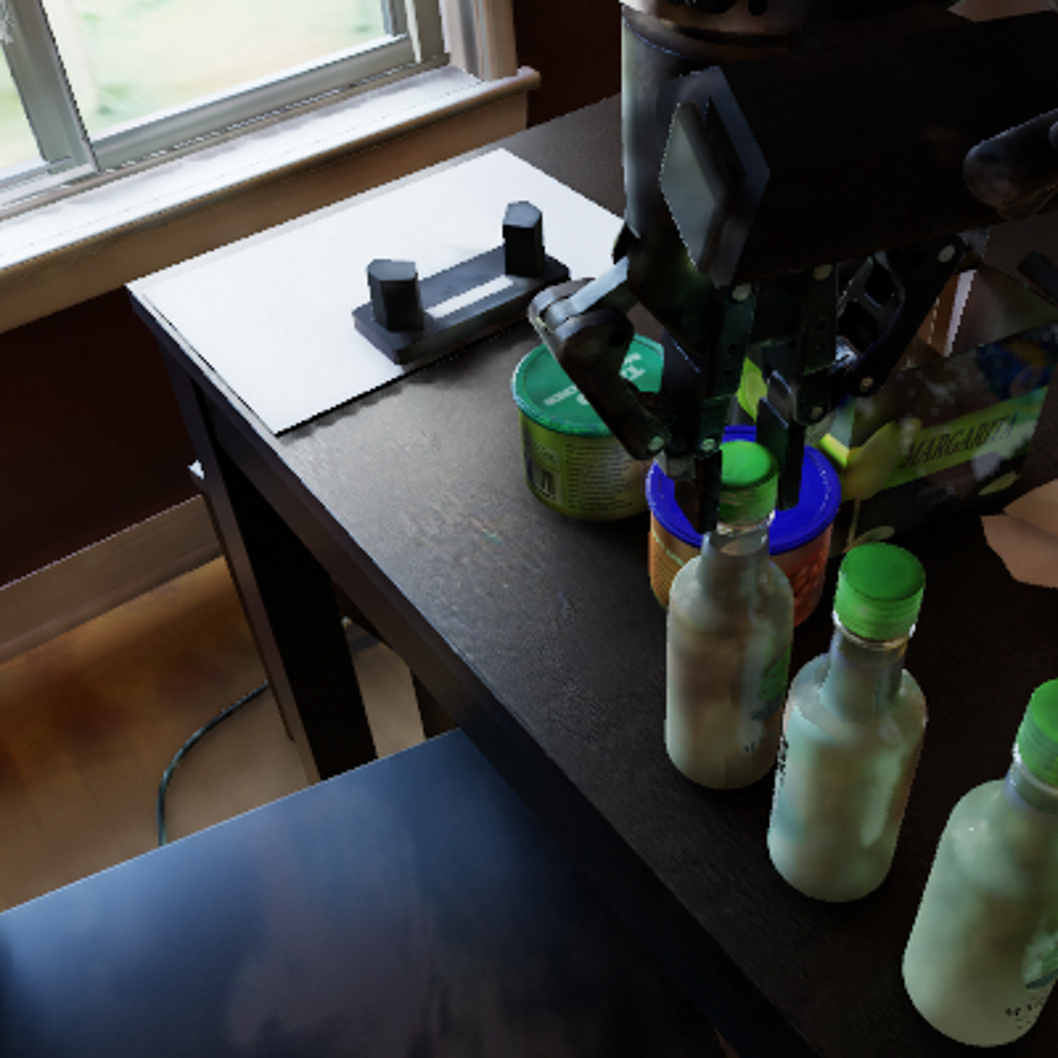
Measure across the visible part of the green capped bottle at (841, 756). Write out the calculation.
Physical size ~ 4.7 cm
Endpoints: (780, 742), (915, 773)
Size in pixels = sqrt((915 - 780)**2 + (773 - 742)**2) = 139 px
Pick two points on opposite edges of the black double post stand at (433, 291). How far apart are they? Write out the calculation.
Physical size ~ 13.2 cm
Endpoints: (354, 328), (544, 241)
Size in pixels = sqrt((544 - 354)**2 + (328 - 241)**2) = 209 px
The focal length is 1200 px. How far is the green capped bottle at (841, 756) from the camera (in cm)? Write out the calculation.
Distance from the camera = focal length * physical size / size in pixels = 1200 * 4.7 / 139 = 40.6 cm
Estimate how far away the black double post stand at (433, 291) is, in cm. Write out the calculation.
Distance from the camera = focal length * physical size / size in pixels = 1200 * 13.2 / 209 = 75.8 cm
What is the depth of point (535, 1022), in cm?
72.6
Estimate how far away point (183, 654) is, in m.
1.587
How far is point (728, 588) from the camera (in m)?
0.435
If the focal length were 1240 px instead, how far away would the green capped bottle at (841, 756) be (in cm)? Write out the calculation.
Distance from the camera = focal length * physical size / size in pixels = 1240 * 4.7 / 139 = 41.9 cm
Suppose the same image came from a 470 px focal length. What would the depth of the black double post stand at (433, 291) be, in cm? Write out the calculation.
Distance from the camera = focal length * physical size / size in pixels = 470 * 13.2 / 209 = 29.7 cm
